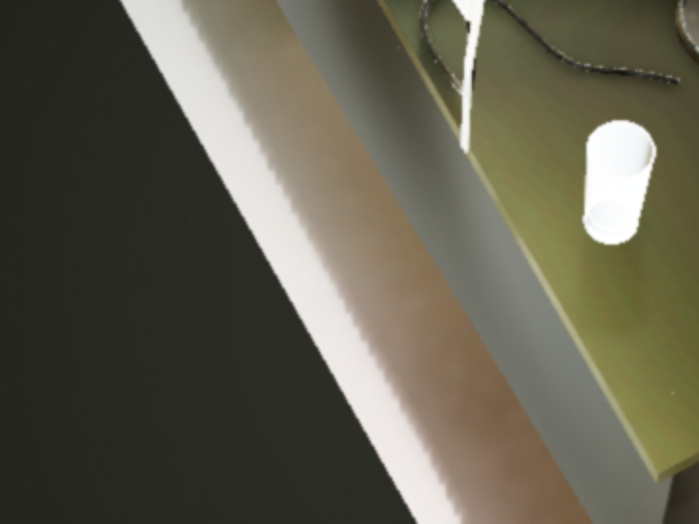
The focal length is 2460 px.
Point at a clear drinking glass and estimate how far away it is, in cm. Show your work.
Pixel: (604, 204)
Opposite edges: (586, 181), (648, 183)
Span in the image = sqrt((648 - 586)**2 + (183 - 181)**2) = 62 px
Real span ~ 6.1 cm
Distance = focal length * real span / span in the image = 2460 * 6.1 / 62 = 242.0 cm
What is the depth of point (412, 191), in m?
3.021
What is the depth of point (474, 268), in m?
2.904
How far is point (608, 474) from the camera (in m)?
2.742
